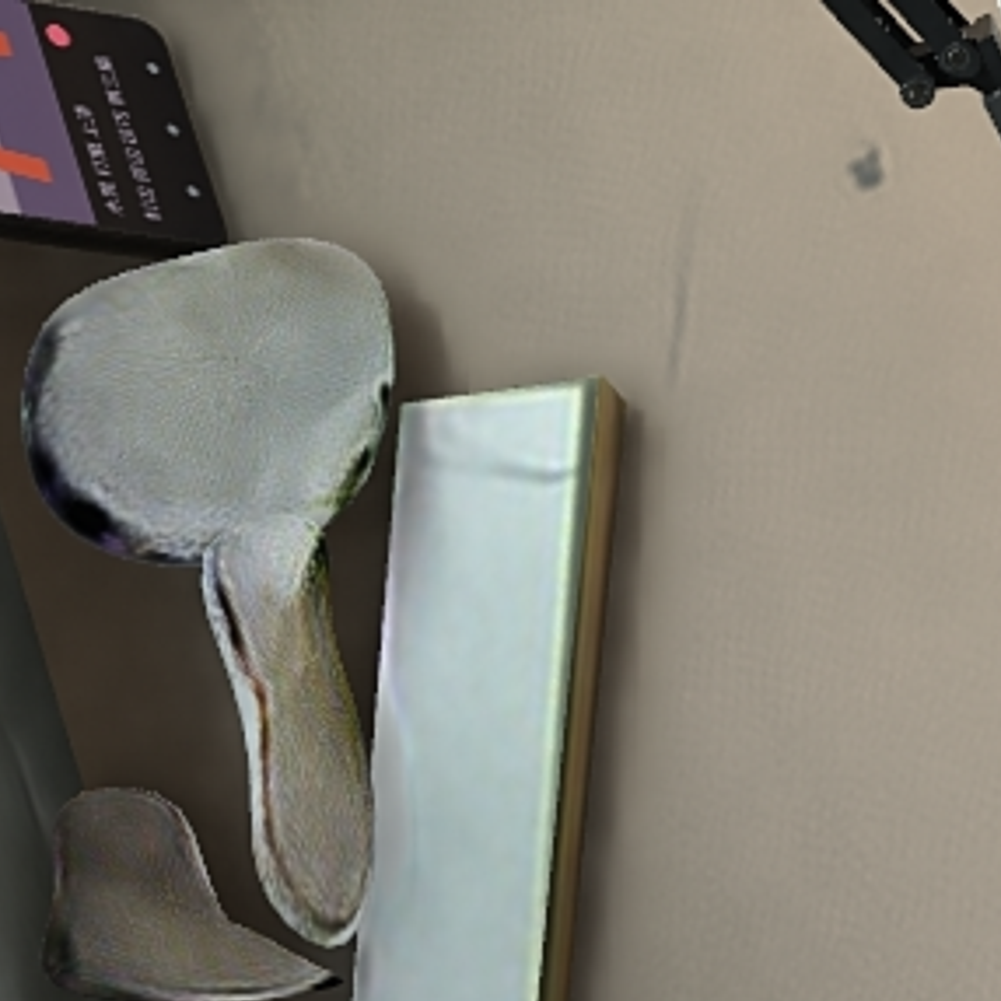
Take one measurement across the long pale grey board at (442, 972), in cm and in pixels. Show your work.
Actual span: about 5.0 cm
Edge pixels: (357, 965), (570, 983)
Apparent span = sqrt((570 - 357)^2 + (983 - 965)^2) = 214 px
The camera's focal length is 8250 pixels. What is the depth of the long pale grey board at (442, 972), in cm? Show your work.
Distance from the camera = focal length * actual span / apparent span = 8250 * 5.0 / 214 = 192.8 cm
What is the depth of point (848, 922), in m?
1.911
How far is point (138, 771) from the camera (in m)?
2.003
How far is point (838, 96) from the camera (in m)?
1.990
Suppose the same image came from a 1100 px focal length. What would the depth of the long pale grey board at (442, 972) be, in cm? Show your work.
Distance from the camera = focal length * actual span / apparent span = 1100 * 5.0 / 214 = 25.7 cm
